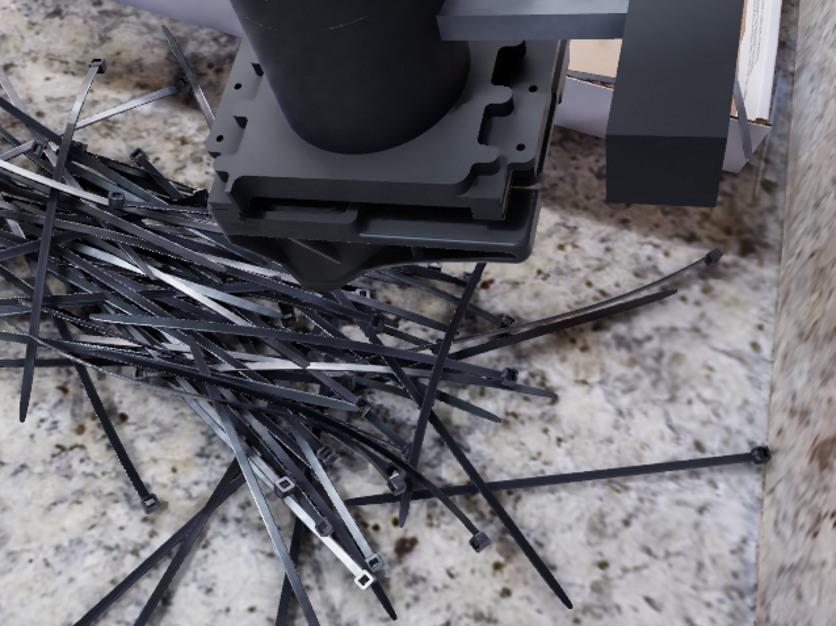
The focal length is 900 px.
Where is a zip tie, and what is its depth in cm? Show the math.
Pixel: (242, 331)
Endpoints: (100, 313), (436, 357)
Size in the image = sqrt((436 - 100)^2 + (357 - 313)^2) = 339 px
True size: about 15.6 cm
Distance from the camera = focal length * true size / size in the image = 900 * 15.6 / 339 = 41.4 cm
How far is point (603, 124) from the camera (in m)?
0.47
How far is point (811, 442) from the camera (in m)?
0.38
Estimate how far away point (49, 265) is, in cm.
42.6
